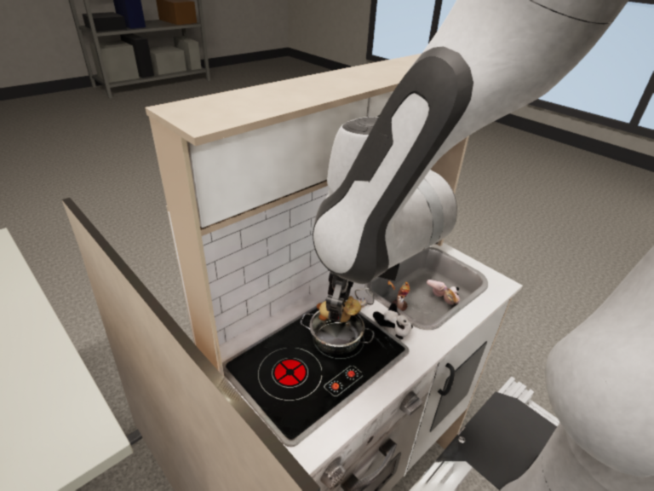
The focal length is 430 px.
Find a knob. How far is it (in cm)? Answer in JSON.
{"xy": [336, 473], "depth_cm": 64.2}
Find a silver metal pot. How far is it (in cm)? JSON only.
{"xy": [324, 332], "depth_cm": 79.5}
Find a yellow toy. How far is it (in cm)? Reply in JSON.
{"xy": [354, 306], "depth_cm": 72.4}
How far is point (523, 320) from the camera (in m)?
1.814
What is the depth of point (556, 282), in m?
2.025
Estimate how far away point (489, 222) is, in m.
2.431
